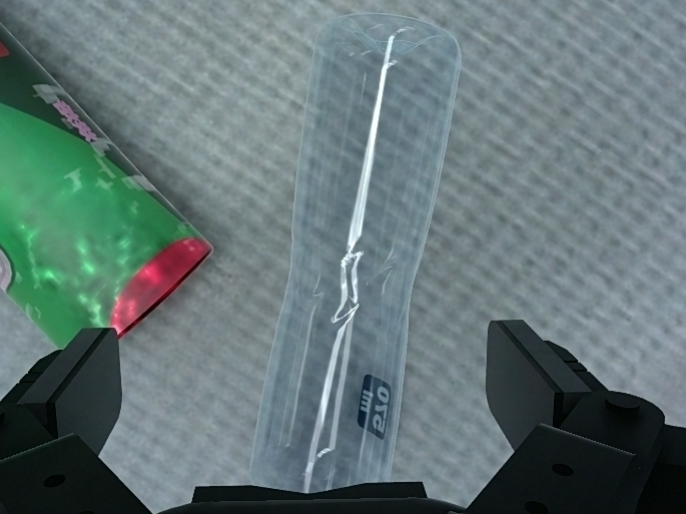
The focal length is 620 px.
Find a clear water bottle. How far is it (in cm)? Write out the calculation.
Location: (391, 74)
Opposite edges: (291, 244), (418, 264)
Apparent span = sqrt((418 - 291)**2 + (264 - 244)**2) = 129 px
Actual span ~ 5.0 cm
Depth = focal length * actual span / apparent span = 620 * 5.0 / 129 = 24.0 cm
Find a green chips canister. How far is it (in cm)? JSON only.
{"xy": [39, 151], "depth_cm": 21.4}
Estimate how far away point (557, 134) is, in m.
0.285
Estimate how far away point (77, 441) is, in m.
0.084
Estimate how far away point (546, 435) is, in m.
0.084
